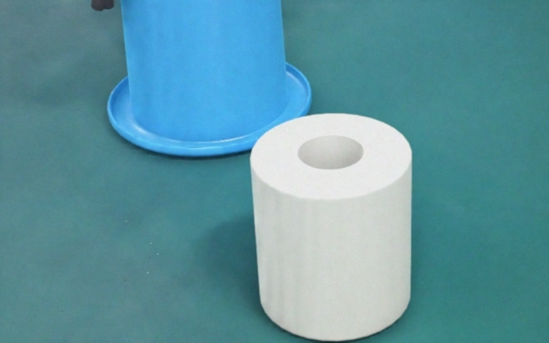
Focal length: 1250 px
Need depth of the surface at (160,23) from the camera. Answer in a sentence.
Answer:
In this image, the depth of the surface at (160,23) is roughly 416 millimetres.
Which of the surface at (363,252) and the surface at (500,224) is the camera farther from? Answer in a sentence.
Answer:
Of the surface at (363,252) and the surface at (500,224), the one farther from the camera is the surface at (500,224).
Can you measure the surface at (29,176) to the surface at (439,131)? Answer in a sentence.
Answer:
The vector from the surface at (29,176) to the surface at (439,131) has a length of 144 millimetres.
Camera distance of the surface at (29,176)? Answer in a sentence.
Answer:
The range from the camera to the surface at (29,176) is 427 millimetres.
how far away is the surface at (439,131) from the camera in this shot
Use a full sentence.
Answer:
The distance between the camera and the surface at (439,131) comes out to 439 millimetres.
